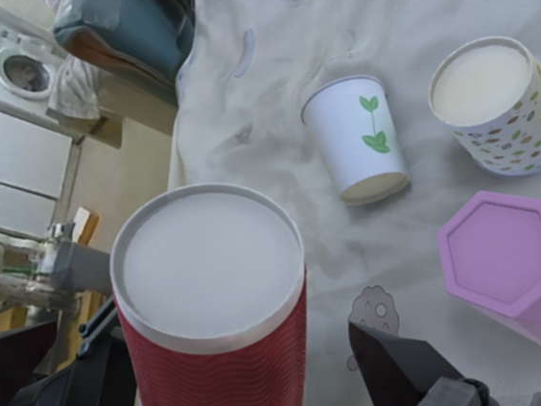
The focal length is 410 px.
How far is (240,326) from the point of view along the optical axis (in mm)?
126

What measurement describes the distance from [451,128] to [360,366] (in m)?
0.16

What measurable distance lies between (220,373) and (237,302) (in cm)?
2.3

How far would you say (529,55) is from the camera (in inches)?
8.55

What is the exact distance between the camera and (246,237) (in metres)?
0.15

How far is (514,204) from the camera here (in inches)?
6.94

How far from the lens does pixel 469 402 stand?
0.07m

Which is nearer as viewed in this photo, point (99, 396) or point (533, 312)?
point (533, 312)

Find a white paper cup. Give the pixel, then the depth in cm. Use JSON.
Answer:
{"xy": [368, 165], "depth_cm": 29.8}

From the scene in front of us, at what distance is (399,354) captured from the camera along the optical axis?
0.10 metres

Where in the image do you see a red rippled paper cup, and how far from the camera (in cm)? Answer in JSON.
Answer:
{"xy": [170, 278], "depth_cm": 13.5}

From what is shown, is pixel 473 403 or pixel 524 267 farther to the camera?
pixel 524 267

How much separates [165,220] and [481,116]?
0.18m

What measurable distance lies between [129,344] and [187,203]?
0.173ft

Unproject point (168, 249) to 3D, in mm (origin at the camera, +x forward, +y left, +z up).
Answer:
(143, 36, -16)

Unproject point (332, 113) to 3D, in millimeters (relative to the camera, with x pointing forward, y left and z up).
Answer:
(316, -46, 68)

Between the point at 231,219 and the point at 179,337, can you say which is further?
the point at 231,219

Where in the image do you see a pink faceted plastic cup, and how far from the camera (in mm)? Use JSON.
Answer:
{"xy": [535, 290], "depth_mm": 163}

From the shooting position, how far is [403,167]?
0.31m

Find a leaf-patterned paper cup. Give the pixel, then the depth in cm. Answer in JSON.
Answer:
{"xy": [518, 143], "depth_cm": 24.1}

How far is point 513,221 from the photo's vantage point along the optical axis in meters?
0.18
